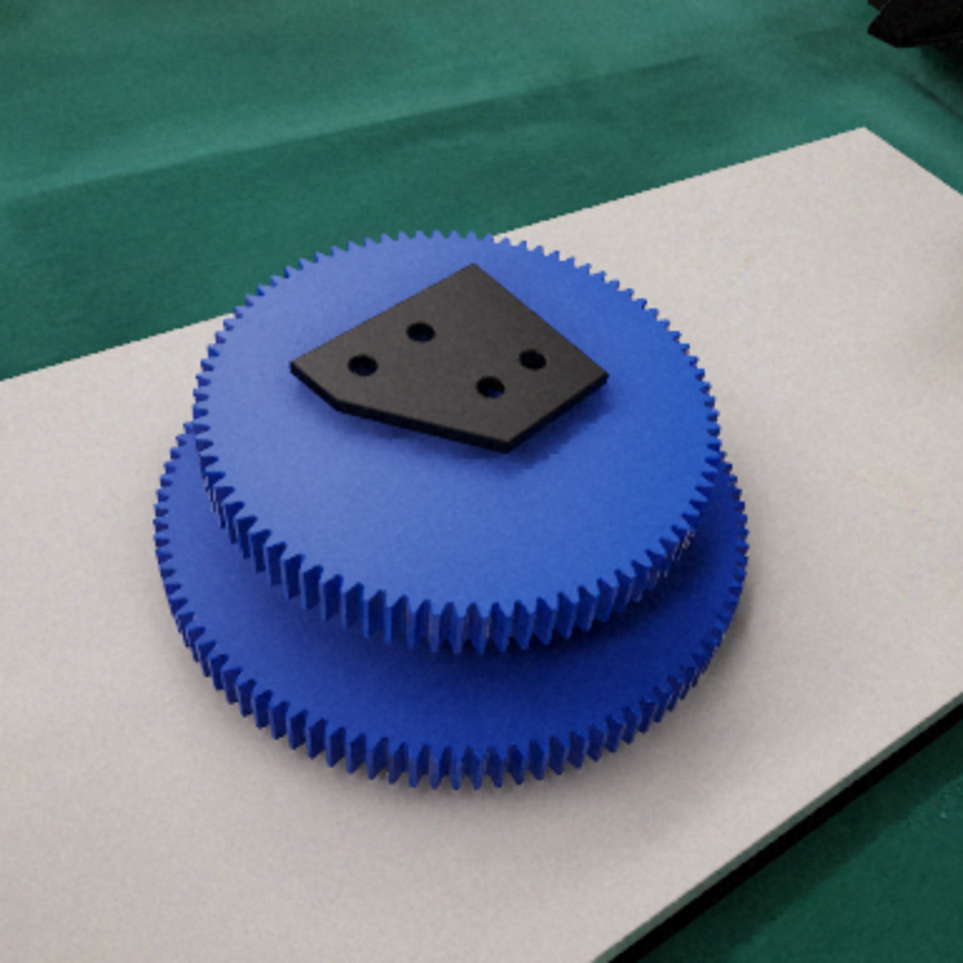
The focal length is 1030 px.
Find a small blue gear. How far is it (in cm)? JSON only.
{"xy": [405, 492], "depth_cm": 21.6}
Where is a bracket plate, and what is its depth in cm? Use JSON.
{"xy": [450, 374], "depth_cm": 23.2}
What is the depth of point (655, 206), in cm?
38.8
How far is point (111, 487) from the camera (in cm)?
26.7
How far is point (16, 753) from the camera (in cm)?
21.7
